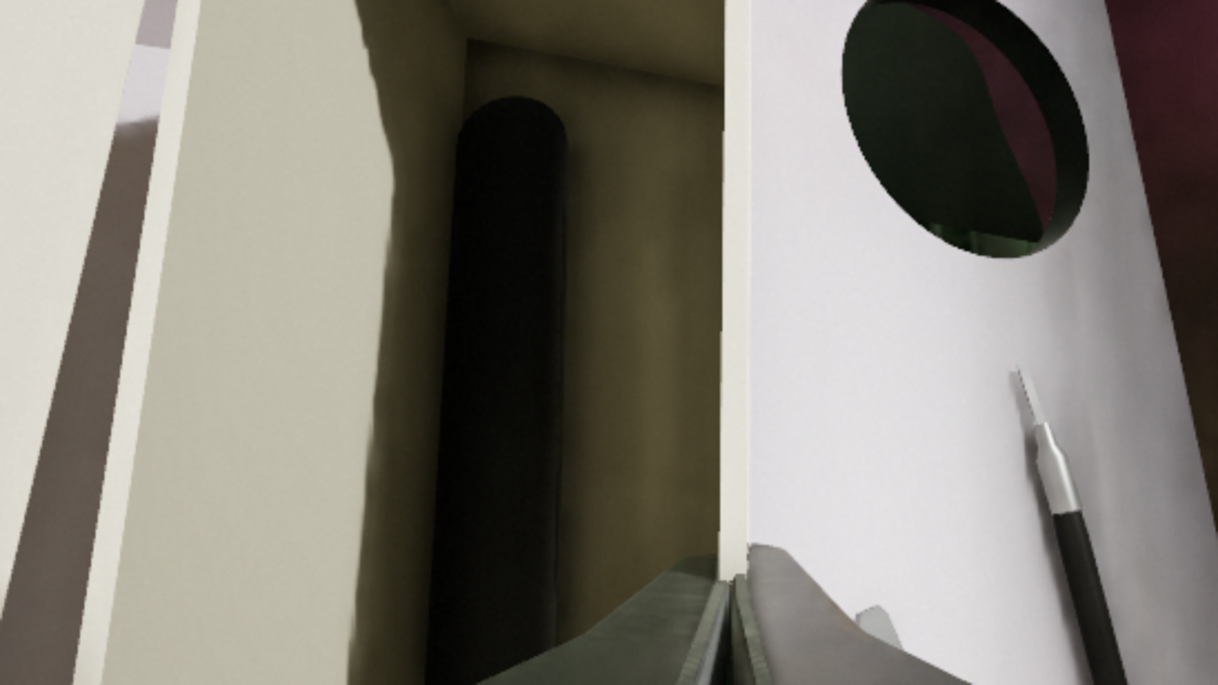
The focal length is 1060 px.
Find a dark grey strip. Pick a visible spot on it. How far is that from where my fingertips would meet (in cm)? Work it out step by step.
Where the fingertips would meet: at (733, 601), depth ≈ 10.9 cm
Dark grey strip: at (492, 548), depth ≈ 18.5 cm
Forward = object depth − fingertip depth = 18.5 − 10.9 = 7.6 cm
Right of the fingertips ≈ -4.3 cm
Down from the fingertips ≈ 1.1 cm
Total distance = √(forward² + right² + down²) = √(7.6² + (-4.3)² + 1.1²) = 8.8 cm
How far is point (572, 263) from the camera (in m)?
0.205
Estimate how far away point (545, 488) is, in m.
0.189
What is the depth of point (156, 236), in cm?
10.3
